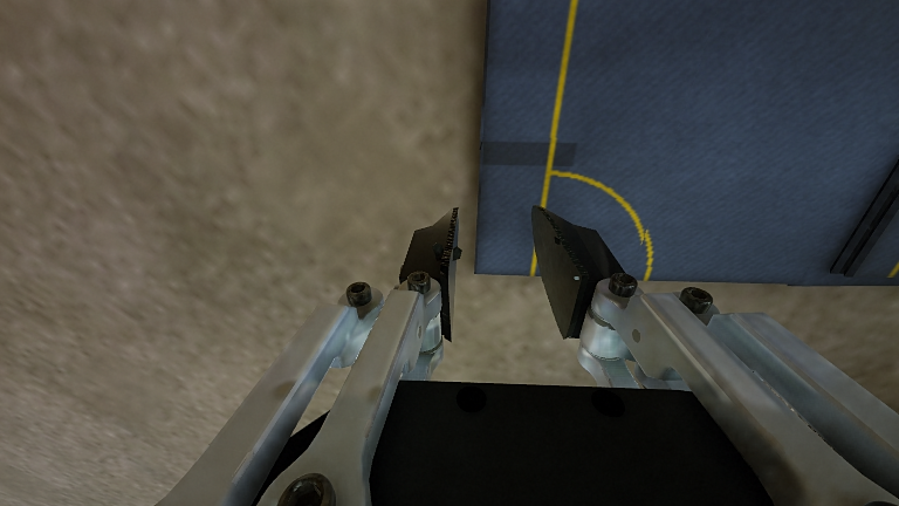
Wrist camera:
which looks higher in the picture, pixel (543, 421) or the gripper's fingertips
the gripper's fingertips
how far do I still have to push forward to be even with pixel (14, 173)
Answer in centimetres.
around 2 cm
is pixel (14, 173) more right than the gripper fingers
no
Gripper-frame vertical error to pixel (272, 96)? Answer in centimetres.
up by 4 cm
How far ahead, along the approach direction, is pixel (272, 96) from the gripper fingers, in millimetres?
around 24 mm
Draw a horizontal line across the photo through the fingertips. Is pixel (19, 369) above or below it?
below
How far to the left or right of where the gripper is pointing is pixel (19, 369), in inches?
left by 14 in
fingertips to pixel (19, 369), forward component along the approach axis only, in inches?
around 1 in
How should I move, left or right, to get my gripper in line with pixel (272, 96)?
left
